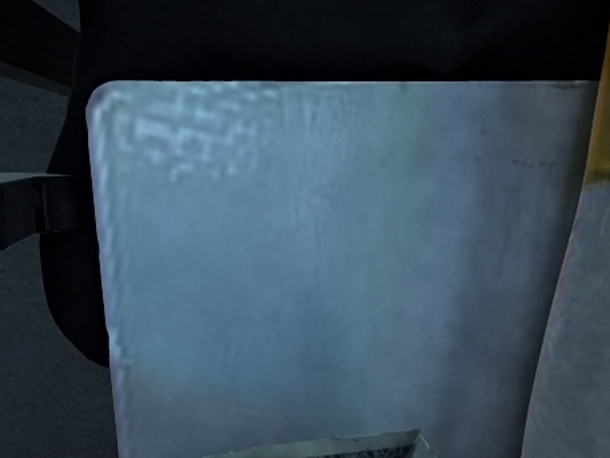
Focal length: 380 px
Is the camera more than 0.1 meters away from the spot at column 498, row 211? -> Yes
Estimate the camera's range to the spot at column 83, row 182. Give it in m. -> 0.126 meters
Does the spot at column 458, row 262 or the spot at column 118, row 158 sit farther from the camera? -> The spot at column 458, row 262
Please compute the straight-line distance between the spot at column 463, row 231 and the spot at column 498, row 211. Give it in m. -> 0.013 meters
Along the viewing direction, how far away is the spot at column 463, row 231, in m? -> 0.137 meters
